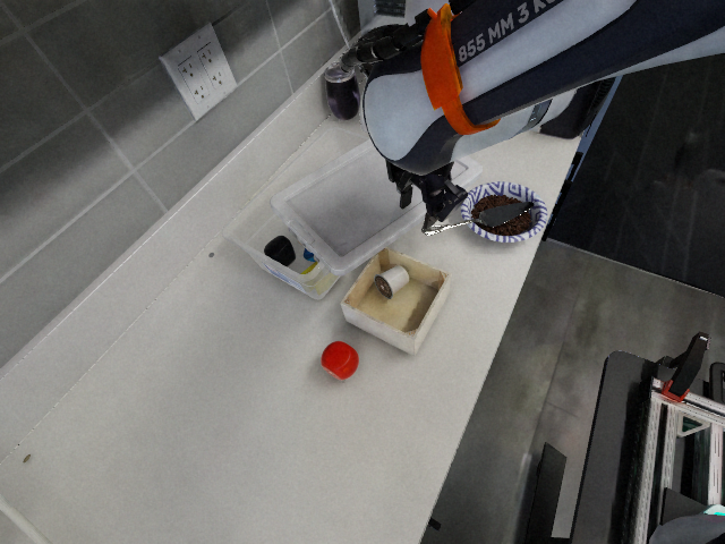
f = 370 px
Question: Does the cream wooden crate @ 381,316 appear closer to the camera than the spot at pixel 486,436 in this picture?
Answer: Yes.

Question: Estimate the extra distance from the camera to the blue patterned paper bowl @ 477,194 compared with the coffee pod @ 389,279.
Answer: About 107 mm.

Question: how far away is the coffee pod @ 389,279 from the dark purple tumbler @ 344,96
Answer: About 519 mm.

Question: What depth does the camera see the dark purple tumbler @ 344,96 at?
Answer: About 896 mm.

